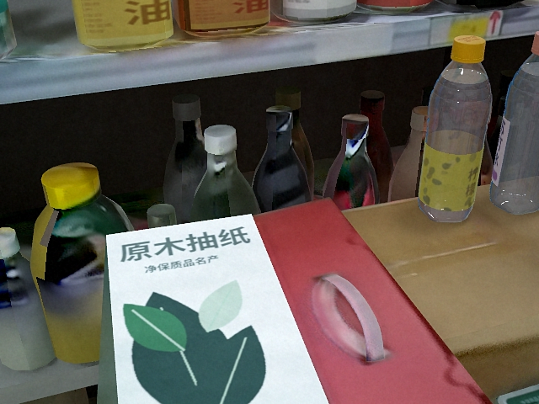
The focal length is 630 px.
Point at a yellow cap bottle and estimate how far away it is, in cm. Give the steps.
Location: (465, 117)
Endpoints: (446, 222), (465, 63)
Apparent size = sqrt((465 - 446)**2 + (222 - 63)**2) = 160 px
True size ~ 17.2 cm
Distance = focal length * true size / apparent size = 630 * 17.2 / 160 = 67.7 cm
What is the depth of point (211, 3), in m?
0.592
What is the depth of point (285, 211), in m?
0.662
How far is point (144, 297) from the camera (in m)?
0.519
